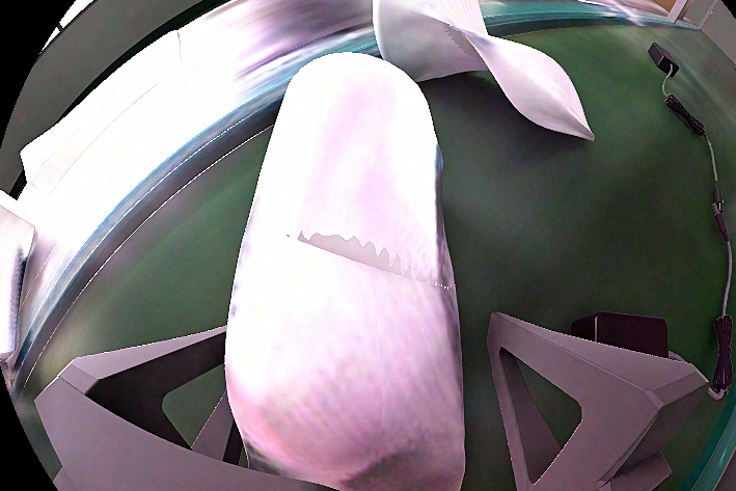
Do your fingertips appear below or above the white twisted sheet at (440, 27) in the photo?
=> below
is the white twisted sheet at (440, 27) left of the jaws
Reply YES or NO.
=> NO
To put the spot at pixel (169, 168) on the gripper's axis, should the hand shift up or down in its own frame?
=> up
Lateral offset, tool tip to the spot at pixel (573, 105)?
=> 0.081m to the right
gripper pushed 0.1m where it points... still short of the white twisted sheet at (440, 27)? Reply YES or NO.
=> NO
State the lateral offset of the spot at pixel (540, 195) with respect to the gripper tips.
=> 0.091m to the right
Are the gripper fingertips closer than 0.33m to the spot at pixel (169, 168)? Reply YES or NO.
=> YES
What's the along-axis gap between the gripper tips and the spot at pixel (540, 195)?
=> 0.064m
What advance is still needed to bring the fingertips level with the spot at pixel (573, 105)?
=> 0.019m
